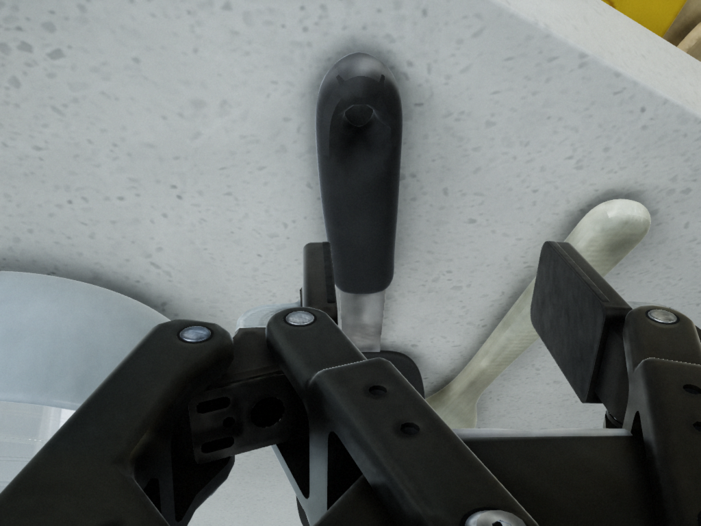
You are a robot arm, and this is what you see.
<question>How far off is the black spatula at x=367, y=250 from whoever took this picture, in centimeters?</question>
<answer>26 centimeters</answer>
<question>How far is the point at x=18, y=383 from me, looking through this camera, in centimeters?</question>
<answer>24 centimeters</answer>
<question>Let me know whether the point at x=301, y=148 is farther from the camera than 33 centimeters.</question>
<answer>no</answer>
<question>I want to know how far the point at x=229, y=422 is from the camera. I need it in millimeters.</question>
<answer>118 millimeters</answer>
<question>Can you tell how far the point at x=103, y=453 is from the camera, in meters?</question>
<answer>0.09 meters</answer>
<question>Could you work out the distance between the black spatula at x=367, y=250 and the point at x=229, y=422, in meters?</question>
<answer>0.15 meters</answer>
